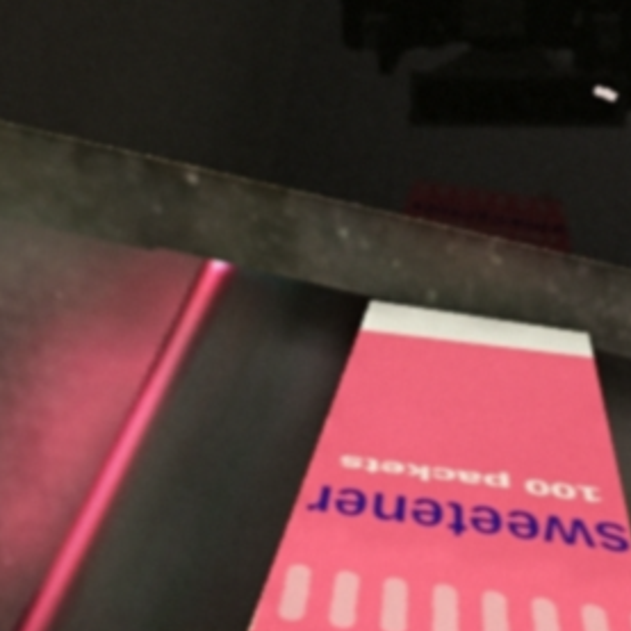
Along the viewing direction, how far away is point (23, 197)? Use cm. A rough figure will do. Approximately 32 centimetres.
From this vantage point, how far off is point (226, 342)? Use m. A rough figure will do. Approximately 0.32 metres.
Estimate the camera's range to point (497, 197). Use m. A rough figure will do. Approximately 0.29 metres.
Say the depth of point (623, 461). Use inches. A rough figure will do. Approximately 12 inches.
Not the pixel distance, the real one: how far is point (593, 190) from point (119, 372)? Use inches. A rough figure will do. Approximately 6 inches.
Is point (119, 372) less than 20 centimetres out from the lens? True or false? False.
